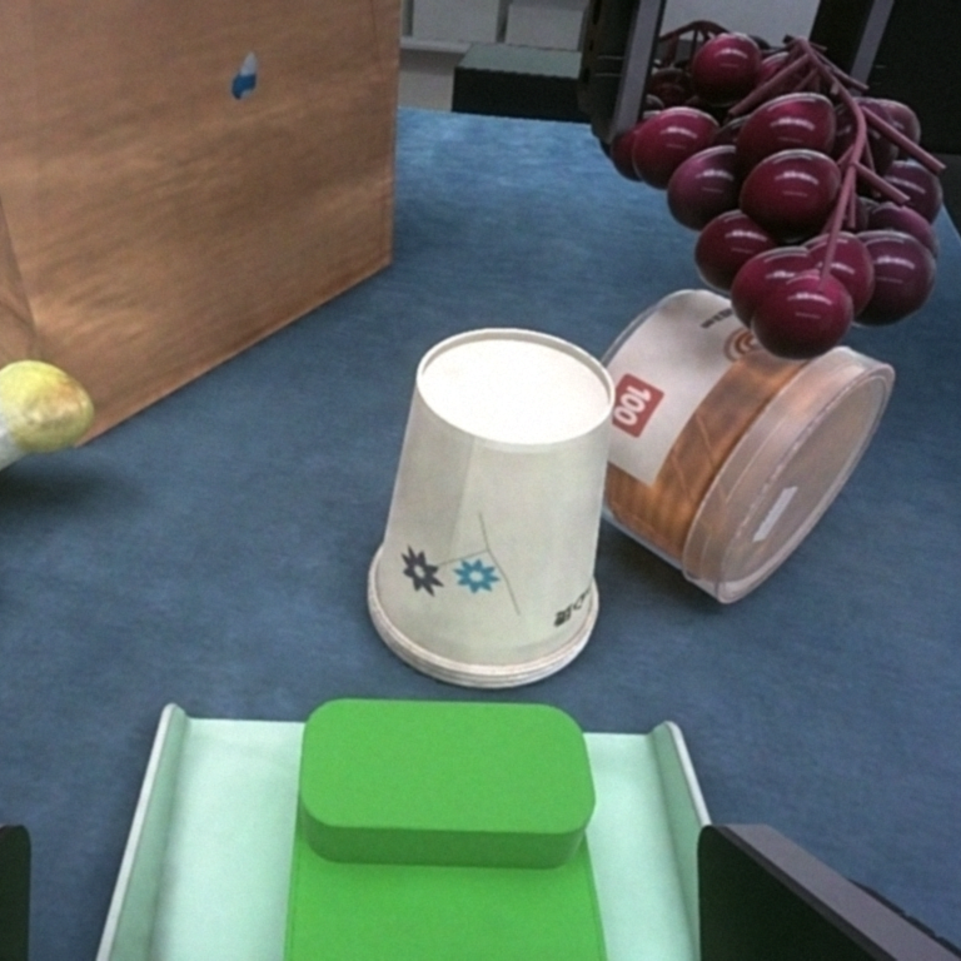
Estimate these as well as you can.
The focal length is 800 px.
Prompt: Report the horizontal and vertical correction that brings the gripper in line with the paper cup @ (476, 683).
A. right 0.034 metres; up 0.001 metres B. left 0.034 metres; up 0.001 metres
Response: A

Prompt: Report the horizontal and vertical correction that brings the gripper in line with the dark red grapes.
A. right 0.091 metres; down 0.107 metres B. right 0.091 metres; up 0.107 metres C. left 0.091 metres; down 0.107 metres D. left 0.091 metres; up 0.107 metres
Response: B

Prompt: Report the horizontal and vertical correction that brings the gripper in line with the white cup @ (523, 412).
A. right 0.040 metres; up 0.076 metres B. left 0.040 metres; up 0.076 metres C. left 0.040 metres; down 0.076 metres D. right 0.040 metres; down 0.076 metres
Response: A

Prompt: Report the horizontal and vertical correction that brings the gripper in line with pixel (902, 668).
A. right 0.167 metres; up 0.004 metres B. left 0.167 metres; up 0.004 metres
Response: A

